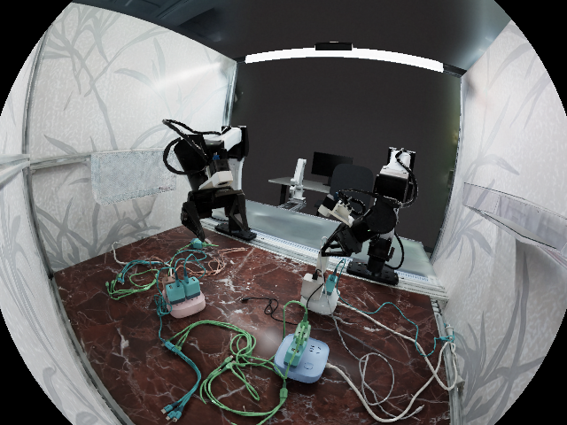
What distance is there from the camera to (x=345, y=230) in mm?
436

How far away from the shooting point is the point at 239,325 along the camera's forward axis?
1.390 feet

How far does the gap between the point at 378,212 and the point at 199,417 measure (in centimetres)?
48.4

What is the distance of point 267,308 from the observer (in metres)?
0.494

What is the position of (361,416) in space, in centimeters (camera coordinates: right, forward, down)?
(13.7, 21.4, 35.6)

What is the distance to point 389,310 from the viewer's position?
0.506 m

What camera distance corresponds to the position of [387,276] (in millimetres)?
654

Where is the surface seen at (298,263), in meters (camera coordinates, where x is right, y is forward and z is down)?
(0.053, 0.738, 0.186)

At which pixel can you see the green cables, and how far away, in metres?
[283, 396], 0.258 metres

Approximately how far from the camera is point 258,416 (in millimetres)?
217

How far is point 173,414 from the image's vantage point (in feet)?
0.587

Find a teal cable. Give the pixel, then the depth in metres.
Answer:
(443,337), 0.368 metres

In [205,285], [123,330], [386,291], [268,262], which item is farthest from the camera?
[268,262]

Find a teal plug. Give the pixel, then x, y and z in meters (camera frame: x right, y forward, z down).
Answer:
(173, 294), at (-0.249, 0.395, 0.185)

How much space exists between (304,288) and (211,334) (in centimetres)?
25.6

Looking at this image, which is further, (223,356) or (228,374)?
(223,356)

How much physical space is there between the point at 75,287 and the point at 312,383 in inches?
26.69

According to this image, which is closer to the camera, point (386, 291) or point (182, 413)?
point (182, 413)

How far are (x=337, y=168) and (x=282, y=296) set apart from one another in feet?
6.064

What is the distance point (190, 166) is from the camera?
0.402m
